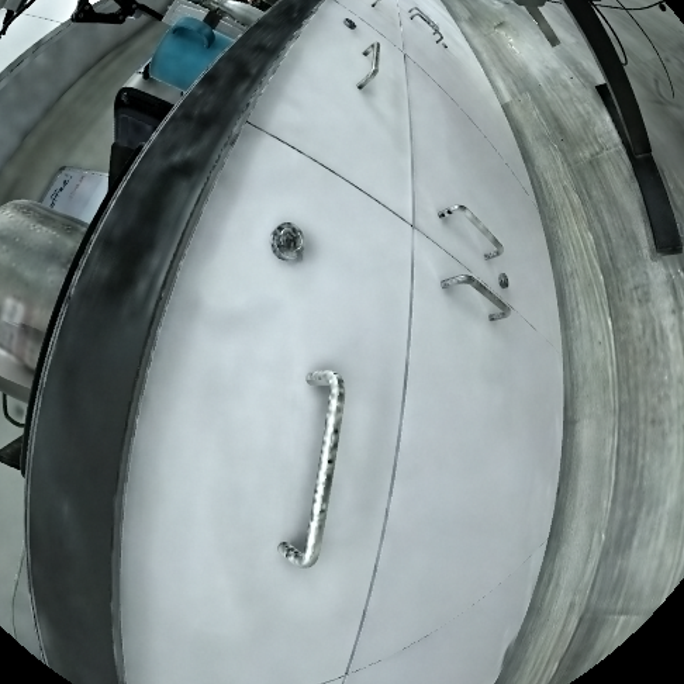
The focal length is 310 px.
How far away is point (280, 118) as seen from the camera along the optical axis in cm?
18.3

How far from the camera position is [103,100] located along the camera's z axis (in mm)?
517

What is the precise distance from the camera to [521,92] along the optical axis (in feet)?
2.796

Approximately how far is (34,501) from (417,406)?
238 mm

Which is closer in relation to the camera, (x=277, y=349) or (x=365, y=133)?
(x=277, y=349)

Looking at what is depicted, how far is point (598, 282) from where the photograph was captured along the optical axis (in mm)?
609

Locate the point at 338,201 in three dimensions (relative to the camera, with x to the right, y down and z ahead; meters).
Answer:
(-0.002, -0.098, 0.206)

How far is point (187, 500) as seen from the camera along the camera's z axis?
12.3 centimetres

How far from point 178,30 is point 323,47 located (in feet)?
0.533

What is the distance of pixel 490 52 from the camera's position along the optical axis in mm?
1002

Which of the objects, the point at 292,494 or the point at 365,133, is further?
the point at 365,133

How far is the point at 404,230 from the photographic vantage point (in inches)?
9.88

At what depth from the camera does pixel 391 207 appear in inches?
9.65

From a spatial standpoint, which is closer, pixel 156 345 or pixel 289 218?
pixel 156 345

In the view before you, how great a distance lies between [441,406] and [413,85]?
0.433 meters

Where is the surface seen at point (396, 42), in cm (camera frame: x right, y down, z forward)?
(10.7, -50.6, 35.8)

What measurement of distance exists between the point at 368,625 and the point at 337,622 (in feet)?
0.121
